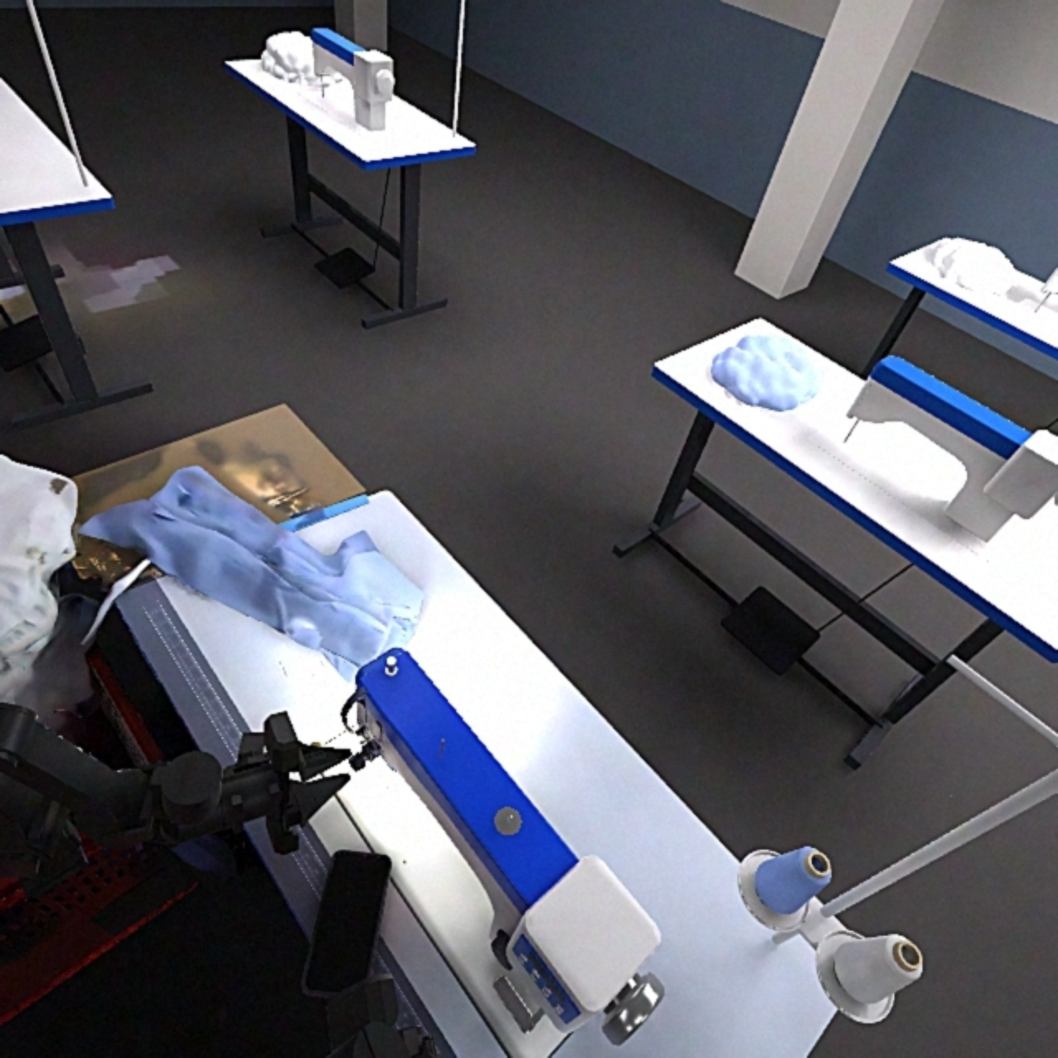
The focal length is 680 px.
1. Judging by the image, how wide do you think the white thread cone at (900, 966) is?
a. 6.3 centimetres
b. 3.5 centimetres
a
2. Checking: how far is the white thread cone at (900, 966) from my camera right now?
a. 14.6 centimetres
b. 69.7 centimetres
c. 24.6 centimetres
d. 41.4 centimetres
b
3. What depth does the camera see the mobile phone at?
a. 45.3 centimetres
b. 86.9 centimetres
b
4. How far are the mobile phone at (344, 905) and the white thread cone at (900, 966) from each other?
a. 63.7 centimetres
b. 29.0 centimetres
a
